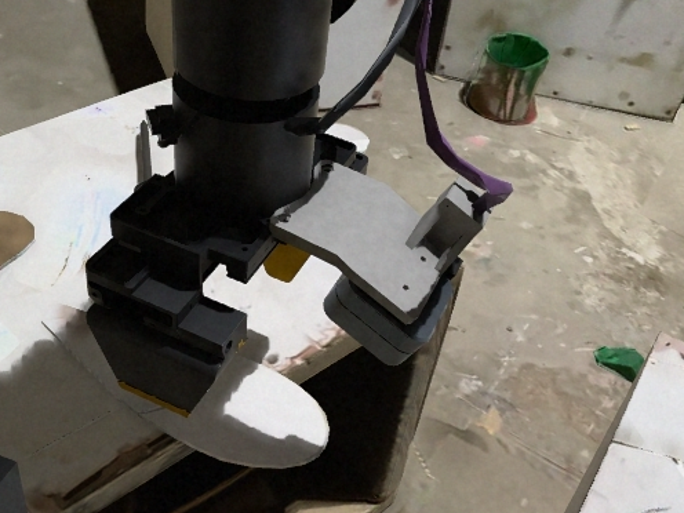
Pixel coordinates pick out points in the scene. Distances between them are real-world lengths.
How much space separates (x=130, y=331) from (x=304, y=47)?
130 mm

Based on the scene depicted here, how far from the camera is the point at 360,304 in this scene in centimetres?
32.0

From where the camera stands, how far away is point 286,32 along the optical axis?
0.912ft

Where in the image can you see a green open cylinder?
(505, 72)

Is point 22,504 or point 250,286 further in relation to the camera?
point 250,286

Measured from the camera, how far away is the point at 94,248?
1.757ft

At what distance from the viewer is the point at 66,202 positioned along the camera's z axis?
56.7 centimetres

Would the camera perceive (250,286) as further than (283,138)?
Yes

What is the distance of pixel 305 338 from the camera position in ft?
1.63

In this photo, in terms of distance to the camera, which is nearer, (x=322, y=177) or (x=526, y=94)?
(x=322, y=177)

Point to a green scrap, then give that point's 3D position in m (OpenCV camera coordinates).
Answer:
(628,366), at (0.320, 0.123, 0.913)

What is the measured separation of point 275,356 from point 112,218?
7.34 inches

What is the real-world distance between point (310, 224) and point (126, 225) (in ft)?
0.23

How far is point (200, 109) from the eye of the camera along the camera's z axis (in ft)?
0.98

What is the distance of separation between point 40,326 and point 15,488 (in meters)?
0.34

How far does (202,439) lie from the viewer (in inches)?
17.03

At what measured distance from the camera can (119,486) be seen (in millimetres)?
420

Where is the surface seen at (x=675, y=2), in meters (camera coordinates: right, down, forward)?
(0.500, -0.382, 1.228)

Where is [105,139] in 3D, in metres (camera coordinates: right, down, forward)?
(-0.179, -0.088, 0.625)
